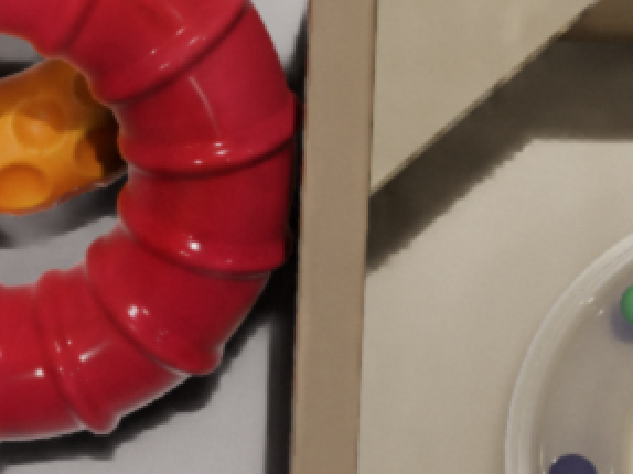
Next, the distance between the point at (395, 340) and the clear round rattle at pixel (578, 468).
39 mm
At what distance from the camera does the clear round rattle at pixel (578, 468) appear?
206 mm
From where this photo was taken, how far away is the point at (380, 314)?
228 mm
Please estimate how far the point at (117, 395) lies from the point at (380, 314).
48 mm
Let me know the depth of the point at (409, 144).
179 mm
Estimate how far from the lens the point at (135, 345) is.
201 mm
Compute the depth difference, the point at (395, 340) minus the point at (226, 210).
35 mm
